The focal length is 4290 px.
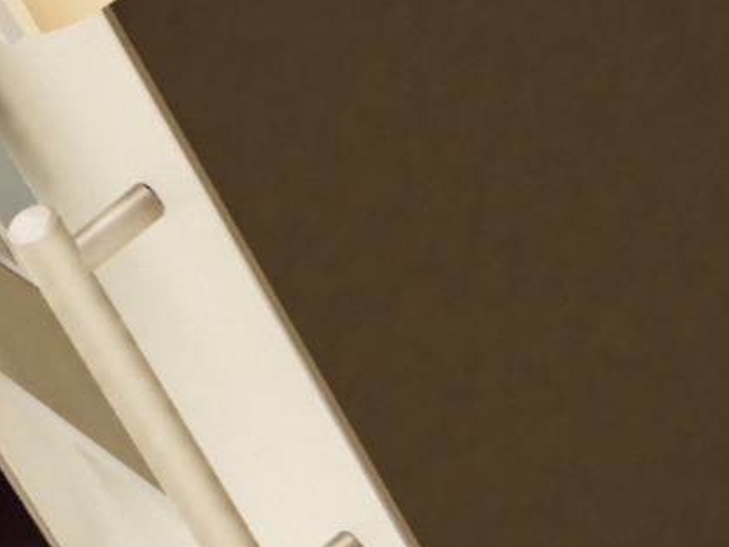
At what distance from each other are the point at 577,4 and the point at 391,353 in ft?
0.275

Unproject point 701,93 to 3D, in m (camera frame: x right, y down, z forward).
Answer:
(0.074, -0.039, 0.936)

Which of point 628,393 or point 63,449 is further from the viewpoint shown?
point 63,449

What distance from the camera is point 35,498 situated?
1.284 m

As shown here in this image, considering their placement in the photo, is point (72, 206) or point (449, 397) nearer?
point (449, 397)

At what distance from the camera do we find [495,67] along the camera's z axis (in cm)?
90.2

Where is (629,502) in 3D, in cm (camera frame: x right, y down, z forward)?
(6.0, 5.1, 96.5)

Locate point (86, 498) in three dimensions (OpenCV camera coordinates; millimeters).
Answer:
(-79, 64, 1218)

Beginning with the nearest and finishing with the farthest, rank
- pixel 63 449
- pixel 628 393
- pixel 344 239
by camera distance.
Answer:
pixel 344 239 → pixel 628 393 → pixel 63 449

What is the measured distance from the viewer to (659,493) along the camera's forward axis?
38.16 inches

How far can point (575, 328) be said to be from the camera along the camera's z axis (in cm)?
93.9

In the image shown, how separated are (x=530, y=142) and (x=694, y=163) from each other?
0.152 feet

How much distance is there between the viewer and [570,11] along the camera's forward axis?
90.8 centimetres

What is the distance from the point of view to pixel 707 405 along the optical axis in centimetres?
96.8

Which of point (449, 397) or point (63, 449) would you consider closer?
point (449, 397)

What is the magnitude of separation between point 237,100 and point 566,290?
0.103 m

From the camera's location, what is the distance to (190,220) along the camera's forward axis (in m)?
0.908

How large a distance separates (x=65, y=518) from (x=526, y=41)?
400 mm

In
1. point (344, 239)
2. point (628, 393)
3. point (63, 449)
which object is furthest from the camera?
point (63, 449)

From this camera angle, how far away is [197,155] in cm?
86.9

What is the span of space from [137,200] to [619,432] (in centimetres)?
12.4

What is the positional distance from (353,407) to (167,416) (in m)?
0.047

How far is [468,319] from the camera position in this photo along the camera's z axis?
36.28 inches
